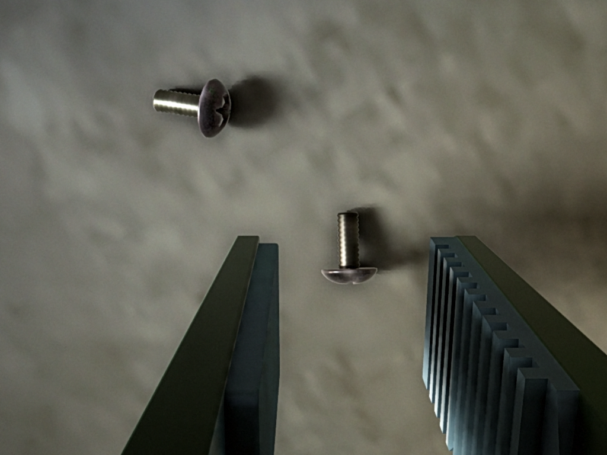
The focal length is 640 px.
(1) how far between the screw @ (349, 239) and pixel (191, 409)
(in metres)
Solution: Close to 0.073 m.
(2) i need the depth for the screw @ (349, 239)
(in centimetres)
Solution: I'd estimate 12.1 cm.
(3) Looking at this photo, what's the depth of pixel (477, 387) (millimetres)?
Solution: About 72 mm from the camera.
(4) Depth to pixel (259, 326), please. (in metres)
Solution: I'd say 0.069 m.
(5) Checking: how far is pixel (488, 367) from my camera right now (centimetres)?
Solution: 6.9 cm, roughly.
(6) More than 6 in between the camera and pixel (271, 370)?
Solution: No.
